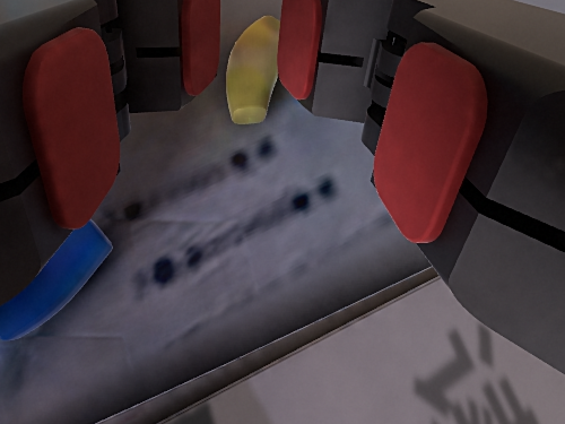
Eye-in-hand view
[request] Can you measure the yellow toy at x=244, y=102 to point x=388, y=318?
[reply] 9.4 centimeters
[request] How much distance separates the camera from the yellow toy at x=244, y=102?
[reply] 15.8 centimeters
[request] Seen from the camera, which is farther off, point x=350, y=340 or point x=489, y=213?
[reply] point x=350, y=340
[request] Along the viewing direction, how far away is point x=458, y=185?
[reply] 6.8 centimeters
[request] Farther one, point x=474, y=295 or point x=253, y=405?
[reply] point x=253, y=405
